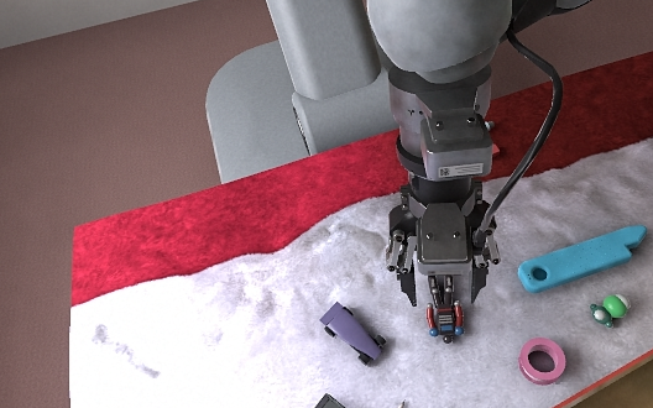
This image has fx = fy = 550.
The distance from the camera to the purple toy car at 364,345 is 0.57 m.
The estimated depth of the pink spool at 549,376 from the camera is 0.51 m.
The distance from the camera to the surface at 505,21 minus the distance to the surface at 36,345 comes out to -0.90 m.
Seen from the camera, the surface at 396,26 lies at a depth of 0.34 m.
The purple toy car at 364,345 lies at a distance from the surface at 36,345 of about 0.98 m.
